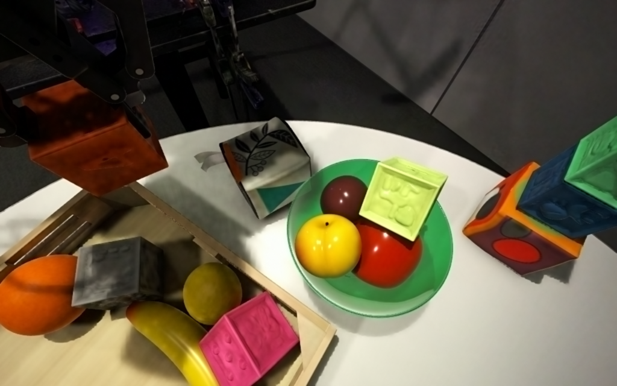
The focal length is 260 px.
Input: Tell me which of the orange block located at <72, 148> and the multicoloured cube located at <511, 244> sits nearer to the lens.
Output: The orange block
Input: How far is the grey block located at <132, 258> from the yellow apple located at <329, 239>?
Output: 0.190m
Input: Please tell me the depth of the blue block located at <559, 213> as seen from the camera.
Output: 0.238m
Input: Is the magenta block located at <233, 345> farther from the camera than the grey block located at <132, 258>? Answer yes or no.
Output: No
